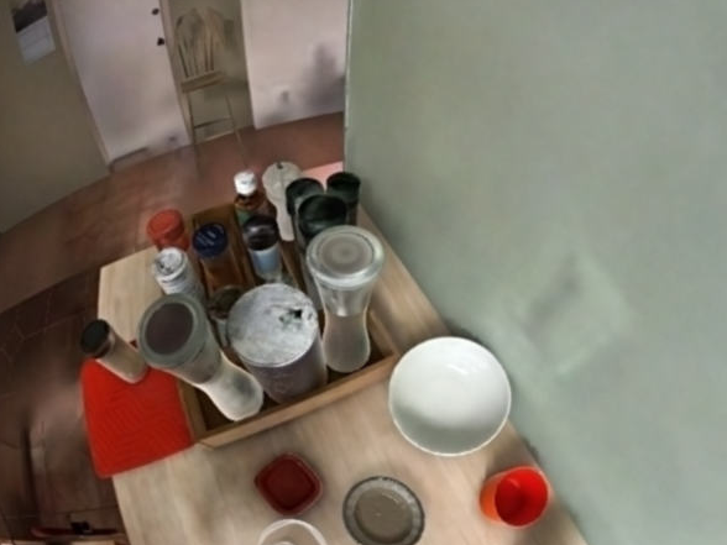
camera distance the white bowl near column 458, row 373 minus the red lid near column 287, row 480	79 millimetres
spatial distance the white bowl near column 458, row 373 to the cylindrical container near column 267, row 324	251 millimetres
which nearer the spice mill near column 233, row 391 or pixel column 453, row 384	the spice mill near column 233, row 391
measured depth of the red orange cup near column 518, row 499	302 millimetres
farther one between pixel column 322, row 249 and pixel column 114, row 397	pixel column 114, row 397
